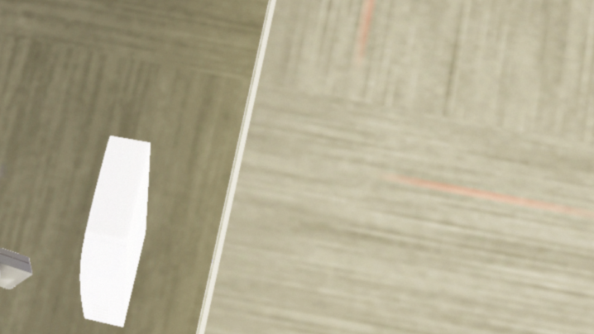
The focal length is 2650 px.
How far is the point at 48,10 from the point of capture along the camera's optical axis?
10.160 feet

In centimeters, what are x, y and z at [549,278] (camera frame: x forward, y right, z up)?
(295.6, 28.2, -12.4)

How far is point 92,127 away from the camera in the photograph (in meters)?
3.015

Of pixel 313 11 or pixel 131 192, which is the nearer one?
pixel 131 192

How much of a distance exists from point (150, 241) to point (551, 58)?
0.538m

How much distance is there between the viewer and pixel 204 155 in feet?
9.864

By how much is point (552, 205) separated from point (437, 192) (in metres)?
0.132

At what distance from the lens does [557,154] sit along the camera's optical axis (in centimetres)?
304.5

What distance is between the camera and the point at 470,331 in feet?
9.552

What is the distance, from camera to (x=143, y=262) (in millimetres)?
2926

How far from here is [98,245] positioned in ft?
5.434

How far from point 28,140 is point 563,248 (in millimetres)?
616

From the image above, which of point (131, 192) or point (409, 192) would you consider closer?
point (131, 192)

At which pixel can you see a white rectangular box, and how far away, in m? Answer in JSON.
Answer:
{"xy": [115, 203], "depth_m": 1.658}

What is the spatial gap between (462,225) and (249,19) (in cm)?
36.4

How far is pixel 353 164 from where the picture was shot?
118.73 inches

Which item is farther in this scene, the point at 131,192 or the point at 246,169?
the point at 246,169

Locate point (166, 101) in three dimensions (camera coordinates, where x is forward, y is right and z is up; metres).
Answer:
(3.042, -0.149, 0.075)
